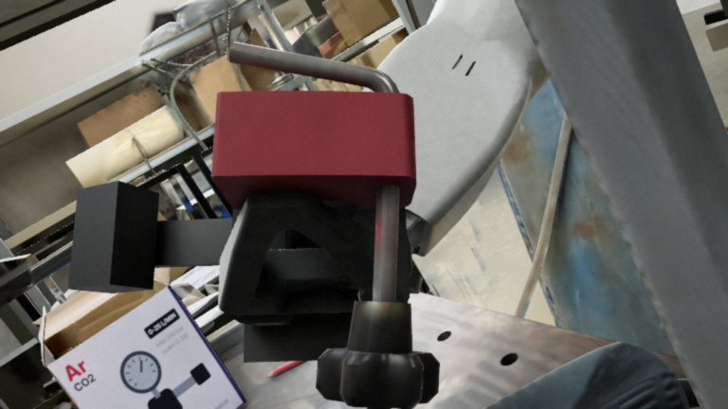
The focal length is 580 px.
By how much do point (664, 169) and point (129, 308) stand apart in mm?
659

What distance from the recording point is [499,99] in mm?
341

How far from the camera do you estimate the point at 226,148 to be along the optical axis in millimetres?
135

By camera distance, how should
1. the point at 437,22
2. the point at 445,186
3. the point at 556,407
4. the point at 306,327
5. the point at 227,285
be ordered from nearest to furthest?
the point at 227,285, the point at 306,327, the point at 556,407, the point at 445,186, the point at 437,22

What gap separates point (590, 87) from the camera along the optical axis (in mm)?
159

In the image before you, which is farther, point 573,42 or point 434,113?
point 434,113

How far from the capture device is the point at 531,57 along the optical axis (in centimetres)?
35.9

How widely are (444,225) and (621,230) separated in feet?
0.591

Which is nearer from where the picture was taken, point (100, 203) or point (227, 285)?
point (227, 285)

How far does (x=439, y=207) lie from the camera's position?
322 millimetres

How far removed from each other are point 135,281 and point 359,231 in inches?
4.53

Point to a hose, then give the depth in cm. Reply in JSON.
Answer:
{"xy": [544, 229], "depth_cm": 83.9}

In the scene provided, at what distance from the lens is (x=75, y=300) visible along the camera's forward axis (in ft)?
2.745

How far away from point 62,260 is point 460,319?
1162 millimetres

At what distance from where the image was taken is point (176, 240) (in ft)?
0.833

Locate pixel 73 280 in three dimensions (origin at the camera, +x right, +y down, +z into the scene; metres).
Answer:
(-0.117, 0.031, 0.234)

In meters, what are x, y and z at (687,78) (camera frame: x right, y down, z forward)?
(0.087, -0.034, 0.156)

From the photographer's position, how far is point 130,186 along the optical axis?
24.0 centimetres
